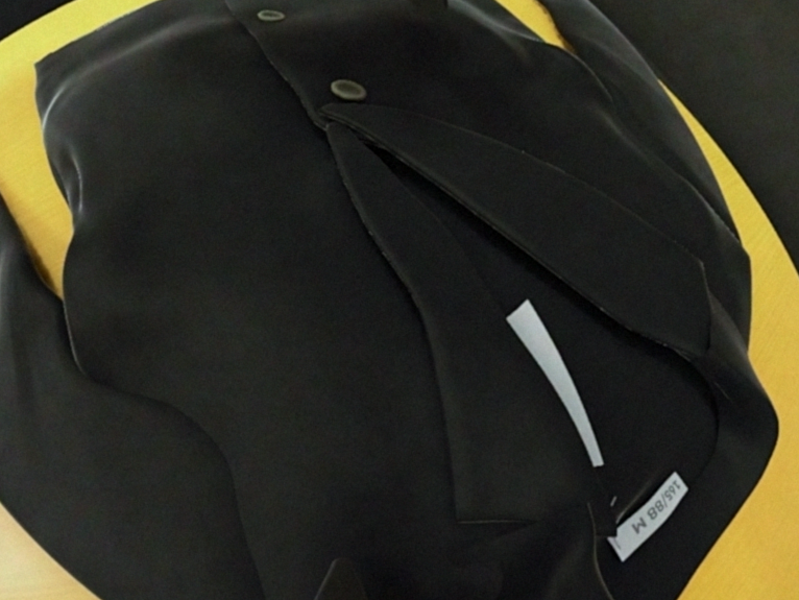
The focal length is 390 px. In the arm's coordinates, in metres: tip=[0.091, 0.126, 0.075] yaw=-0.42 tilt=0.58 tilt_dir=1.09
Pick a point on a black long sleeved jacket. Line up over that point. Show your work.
Black long sleeved jacket: at (353, 259)
Going straight down, the gripper lands at: (341, 540)
Gap right in the image ≈ 0.005 m
Gap up in the image ≈ 0.122 m
Image right, in the arm's axes = (cos(yaw), sin(yaw)) = (cos(-0.42), sin(-0.42)) = (0.913, -0.408)
Image up, in the arm's axes = (-sin(yaw), cos(yaw)) = (0.408, 0.913)
Move = gap right × image right + gap up × image up = 0.005 × (0.913, -0.408) + 0.122 × (0.408, 0.913) = (0.054, 0.109) m
Target = tip + move = (0.091, 0.126) + (0.054, 0.109) = (0.145, 0.235) m
Distance to move = √(0.054² + 0.109²) = 0.122 m
Lined up to begin with (within 0.02 m)? 0.122 ≥ 0.02, so no
